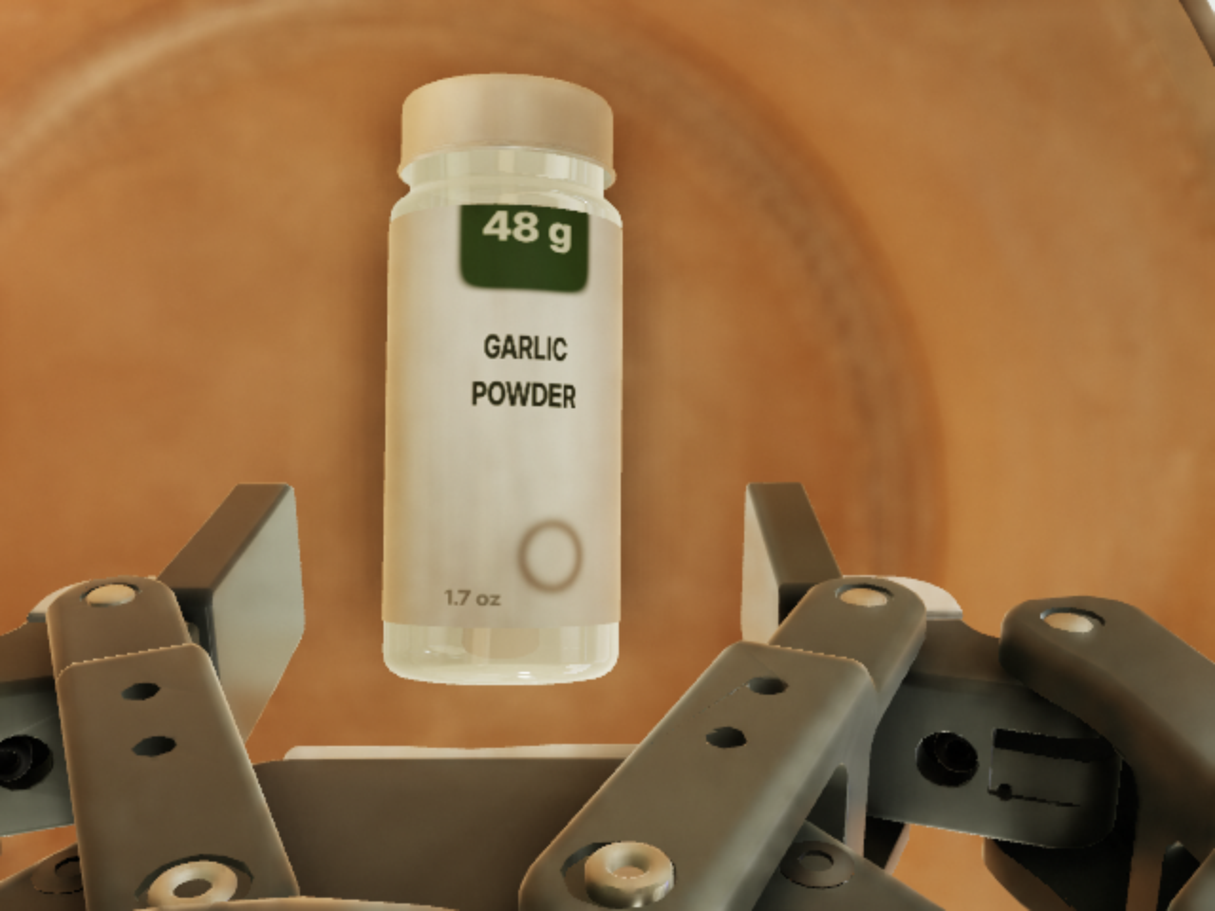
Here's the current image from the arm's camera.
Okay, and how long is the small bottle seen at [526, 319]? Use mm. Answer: about 92 mm
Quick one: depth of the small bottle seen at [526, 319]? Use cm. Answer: about 23.2 cm
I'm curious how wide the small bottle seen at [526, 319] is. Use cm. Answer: about 4.2 cm
